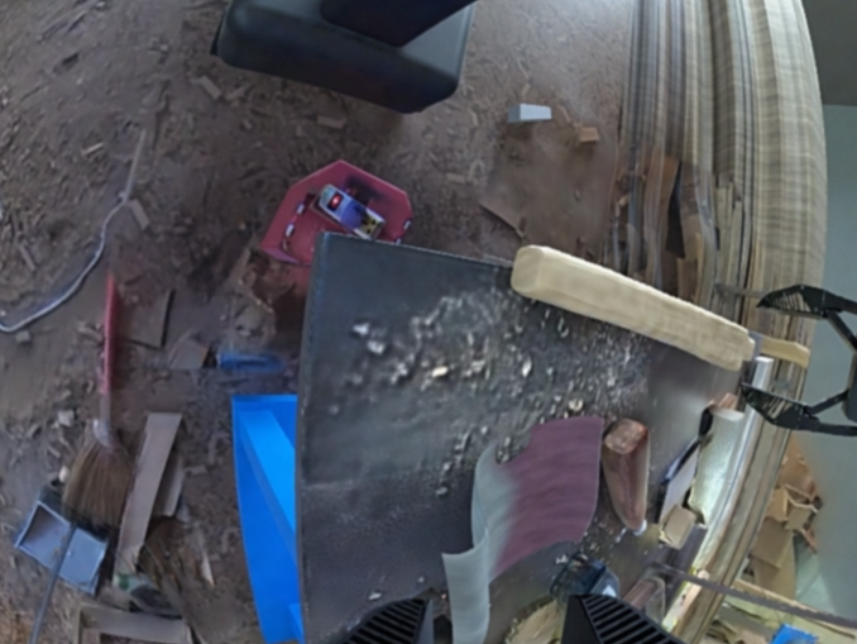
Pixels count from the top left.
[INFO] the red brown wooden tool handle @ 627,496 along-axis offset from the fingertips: 153 mm.
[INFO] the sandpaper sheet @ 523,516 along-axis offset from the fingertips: 104 mm.
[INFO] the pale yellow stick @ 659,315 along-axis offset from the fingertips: 132 mm.
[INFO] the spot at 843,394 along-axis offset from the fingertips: 118 mm.
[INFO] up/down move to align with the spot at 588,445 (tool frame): 20 mm up.
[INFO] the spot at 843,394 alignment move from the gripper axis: 279 mm right and 35 mm up.
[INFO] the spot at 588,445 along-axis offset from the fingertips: 110 mm.
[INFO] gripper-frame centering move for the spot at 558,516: 42 mm right and 28 mm down.
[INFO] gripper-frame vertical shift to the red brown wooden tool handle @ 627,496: 35 mm down.
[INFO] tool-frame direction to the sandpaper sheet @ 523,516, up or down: Down.
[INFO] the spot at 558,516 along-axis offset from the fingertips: 118 mm.
